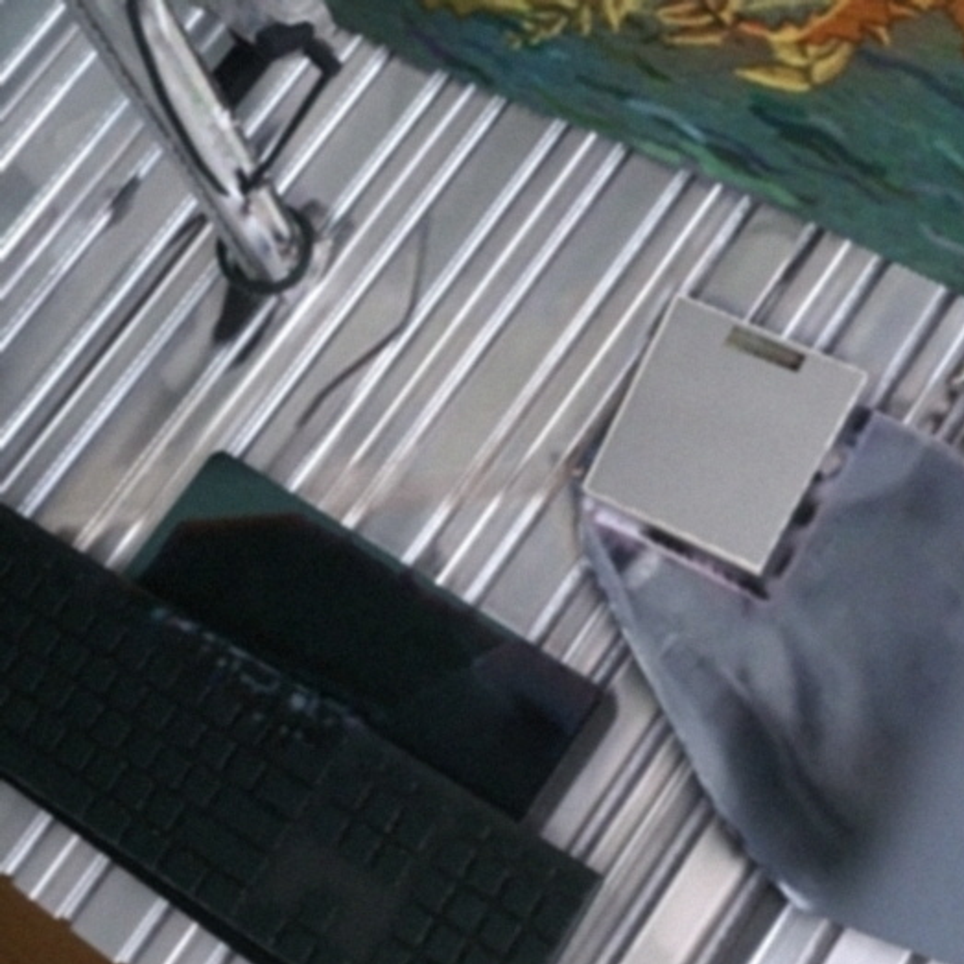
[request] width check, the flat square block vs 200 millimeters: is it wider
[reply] no
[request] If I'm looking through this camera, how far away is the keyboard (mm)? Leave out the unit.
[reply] 703
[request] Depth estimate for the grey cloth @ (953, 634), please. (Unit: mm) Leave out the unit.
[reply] 677
